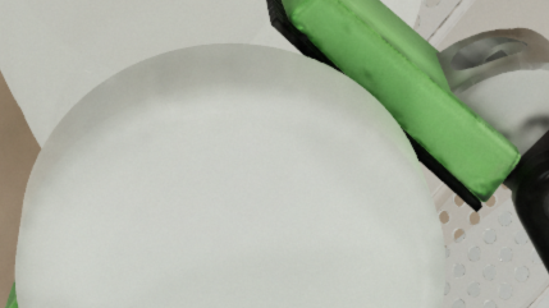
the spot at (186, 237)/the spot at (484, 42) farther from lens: the spot at (484, 42)
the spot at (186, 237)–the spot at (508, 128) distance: 4.7 centimeters
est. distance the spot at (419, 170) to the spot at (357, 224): 1.1 centimeters
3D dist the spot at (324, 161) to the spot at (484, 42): 4.2 centimeters
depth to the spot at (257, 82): 17.0 centimeters
